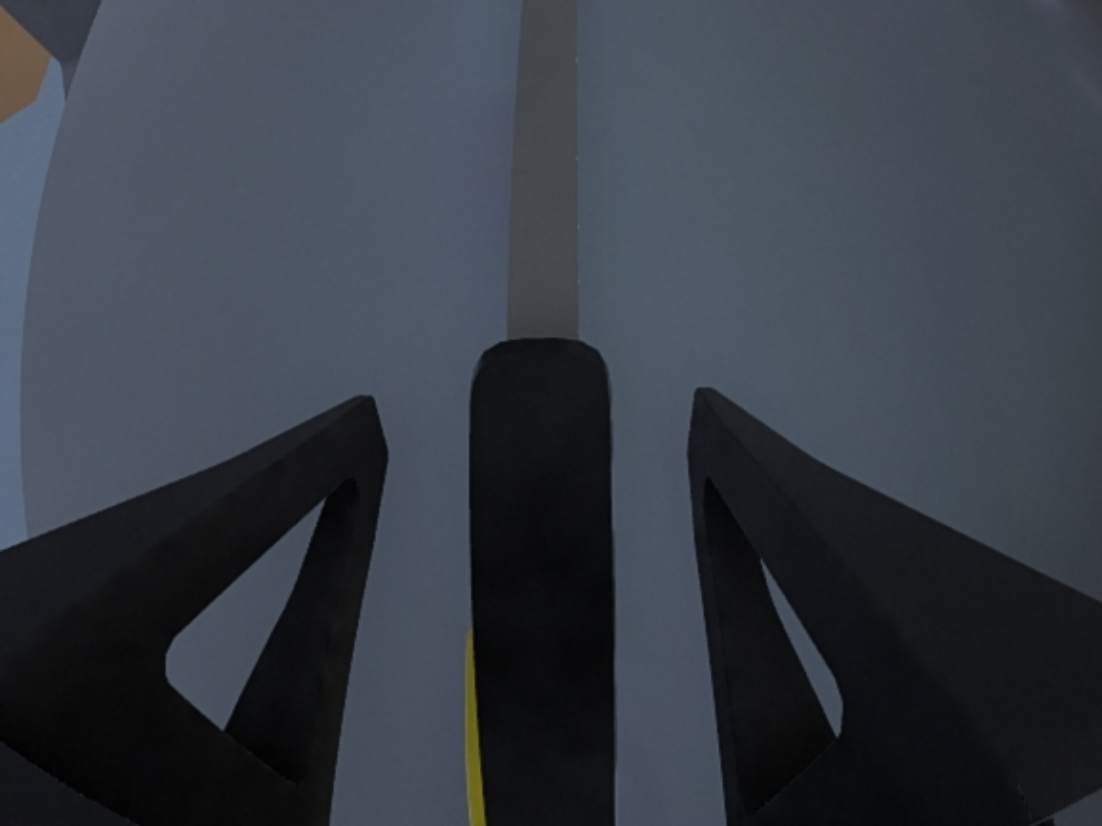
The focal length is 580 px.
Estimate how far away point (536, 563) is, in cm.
8.6
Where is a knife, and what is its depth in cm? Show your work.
Position in the image: (540, 451)
Edges: (469, 434), (613, 434)
Apparent size = 613 − 469 = 144 px
Real size ≈ 2.3 cm
Depth = focal length × real size ÷ apparent size = 580 × 2.3 ÷ 144 = 9.3 cm
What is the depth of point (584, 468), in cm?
9.0
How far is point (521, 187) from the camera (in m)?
0.11
